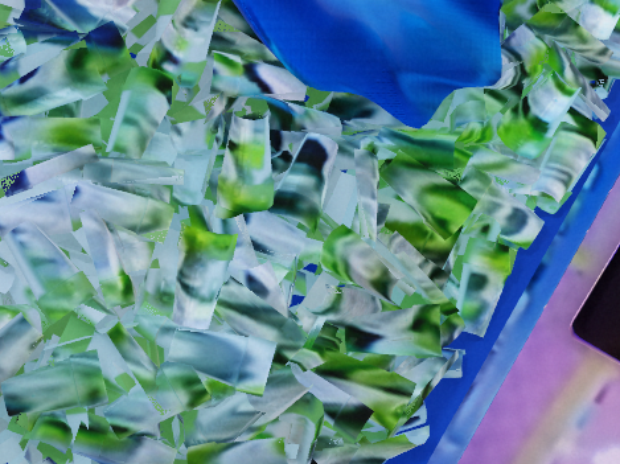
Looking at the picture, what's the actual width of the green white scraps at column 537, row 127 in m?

0.03 m.

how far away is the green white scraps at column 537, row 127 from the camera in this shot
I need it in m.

1.51 m.

